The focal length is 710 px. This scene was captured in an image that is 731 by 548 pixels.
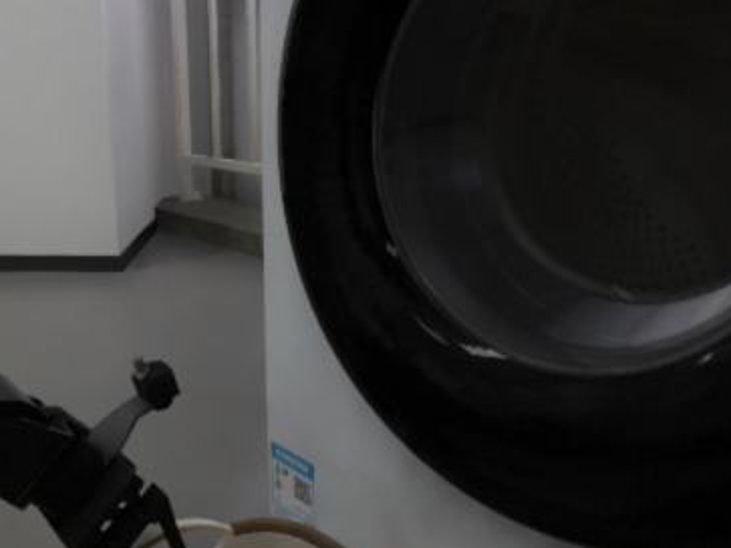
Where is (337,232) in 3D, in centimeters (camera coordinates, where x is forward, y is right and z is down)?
(57.2, -2.4, -3.3)

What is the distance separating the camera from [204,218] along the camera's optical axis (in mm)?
2208

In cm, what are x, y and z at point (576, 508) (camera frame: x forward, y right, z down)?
(44.3, 12.4, 14.0)

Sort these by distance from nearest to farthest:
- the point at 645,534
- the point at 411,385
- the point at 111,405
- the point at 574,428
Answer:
1. the point at 645,534
2. the point at 574,428
3. the point at 411,385
4. the point at 111,405

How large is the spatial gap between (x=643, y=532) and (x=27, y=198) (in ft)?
5.886

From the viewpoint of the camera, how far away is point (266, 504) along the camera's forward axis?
2.879ft

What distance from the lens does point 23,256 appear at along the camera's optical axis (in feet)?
6.051

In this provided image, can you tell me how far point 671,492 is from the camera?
401mm

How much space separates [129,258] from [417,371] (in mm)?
1608

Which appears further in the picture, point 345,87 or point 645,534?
point 345,87

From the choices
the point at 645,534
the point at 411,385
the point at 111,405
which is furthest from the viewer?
the point at 111,405

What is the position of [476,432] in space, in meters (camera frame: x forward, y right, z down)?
(0.496, 0.073, 0.108)

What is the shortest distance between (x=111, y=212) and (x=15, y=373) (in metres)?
0.720

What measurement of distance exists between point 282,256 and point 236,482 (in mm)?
400

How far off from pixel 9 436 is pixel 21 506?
7.0cm

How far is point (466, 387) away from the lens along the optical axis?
0.506 m

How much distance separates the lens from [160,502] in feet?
1.590

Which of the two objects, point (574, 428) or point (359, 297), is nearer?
point (574, 428)

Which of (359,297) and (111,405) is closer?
(359,297)

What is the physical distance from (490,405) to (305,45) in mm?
304

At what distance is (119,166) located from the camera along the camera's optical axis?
6.195ft

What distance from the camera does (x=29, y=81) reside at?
1733 mm

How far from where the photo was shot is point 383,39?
52.2 centimetres
